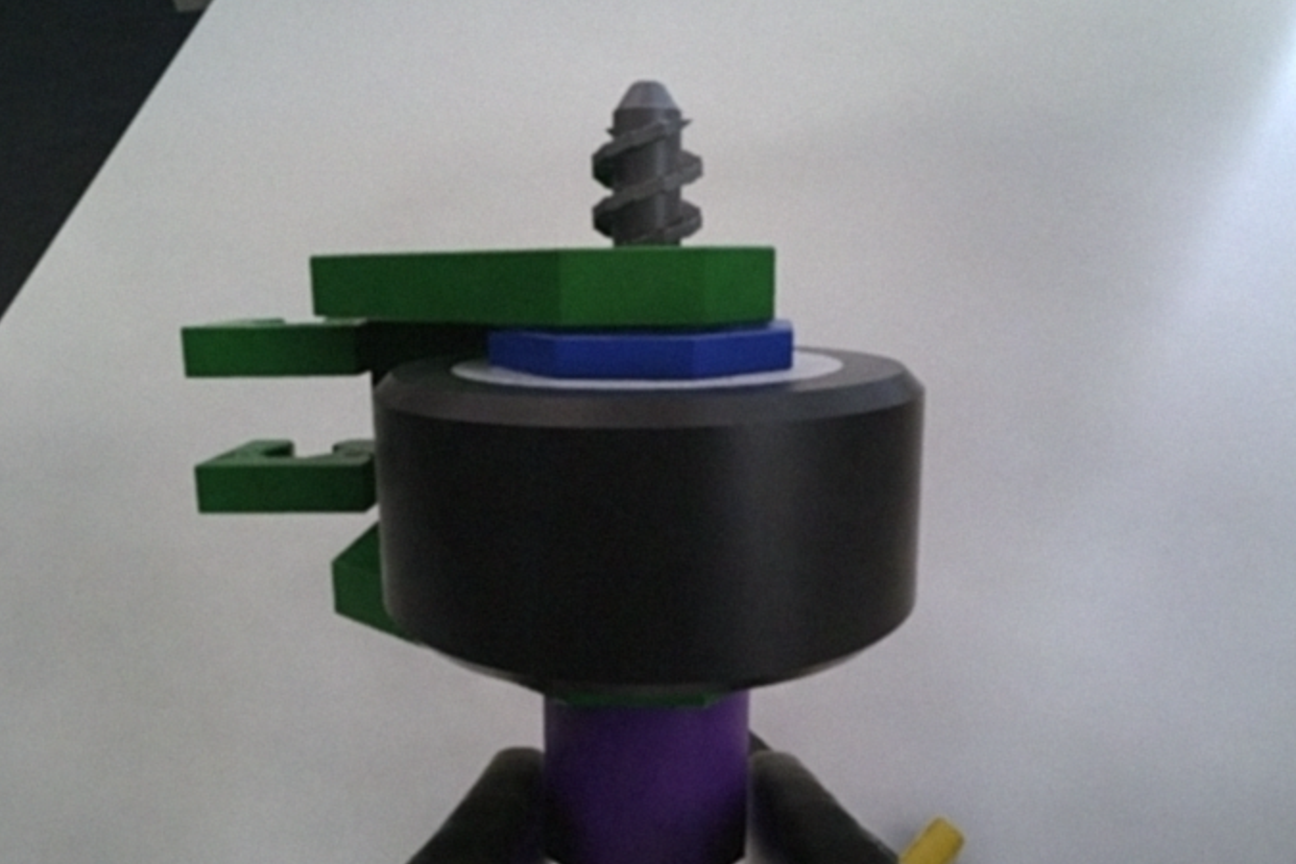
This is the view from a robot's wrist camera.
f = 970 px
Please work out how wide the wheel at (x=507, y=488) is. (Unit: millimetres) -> 26 mm
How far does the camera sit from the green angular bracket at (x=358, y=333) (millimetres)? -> 131 mm from the camera.
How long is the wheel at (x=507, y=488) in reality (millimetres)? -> Roughly 49 mm.
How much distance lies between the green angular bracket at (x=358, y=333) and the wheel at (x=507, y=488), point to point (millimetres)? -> ~62 mm
